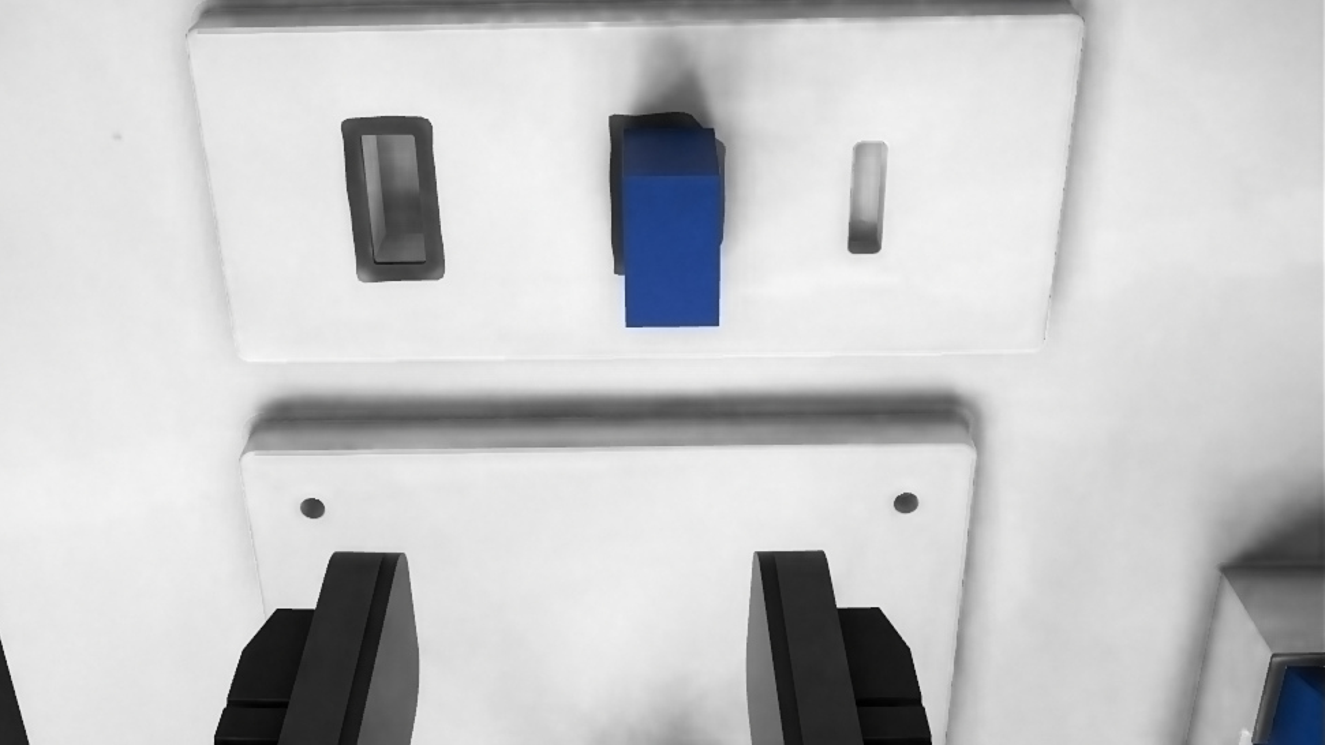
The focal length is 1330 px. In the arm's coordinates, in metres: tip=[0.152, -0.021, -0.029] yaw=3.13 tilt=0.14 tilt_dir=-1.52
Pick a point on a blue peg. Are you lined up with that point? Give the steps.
Blue peg: pixel (684, 212)
Where the gripper would land: (597, 337)
Error right in the picture: about 0.012 m
Error up in the picture: about 0.027 m
Picture right, in the arm's axes = (cos(yaw), sin(yaw)) = (cos(3.13), sin(3.13)) = (-1.000, 0.012)
Picture up, in the arm's axes = (-sin(yaw), cos(yaw)) = (-0.012, -1.000)
Move = error right * picture right + error up * picture up = 0.012 * (-1.000, 0.012) + 0.027 * (-0.012, -1.000) = (-0.012, -0.027) m
Target = tip + move = (0.152, -0.021) + (-0.012, -0.027) = (0.140, -0.048) m
Length of the move = sqrt((-0.012)^2 + (-0.027)^2) = 0.030 m
Lined up (within 0.02 m)? 0.030 >= 0.02, so no
